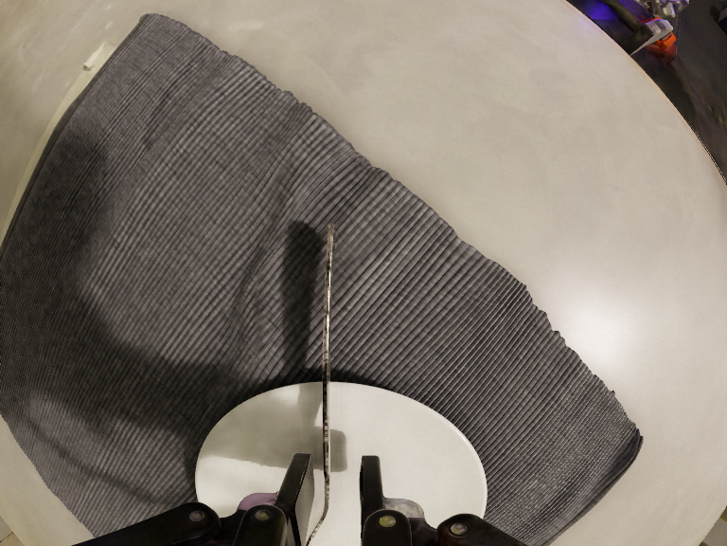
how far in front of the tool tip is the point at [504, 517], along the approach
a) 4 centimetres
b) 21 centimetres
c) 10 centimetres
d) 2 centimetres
d)
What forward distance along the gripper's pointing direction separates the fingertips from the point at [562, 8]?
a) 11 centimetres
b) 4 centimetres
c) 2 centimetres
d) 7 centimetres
c)
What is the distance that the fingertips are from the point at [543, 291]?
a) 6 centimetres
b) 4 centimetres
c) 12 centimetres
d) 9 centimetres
c)
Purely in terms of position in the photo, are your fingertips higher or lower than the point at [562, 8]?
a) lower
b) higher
a)
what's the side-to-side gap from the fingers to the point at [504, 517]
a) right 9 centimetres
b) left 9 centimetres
a)
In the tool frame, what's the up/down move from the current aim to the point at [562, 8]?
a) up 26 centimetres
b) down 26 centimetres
a)
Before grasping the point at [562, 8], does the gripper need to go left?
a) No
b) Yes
a)
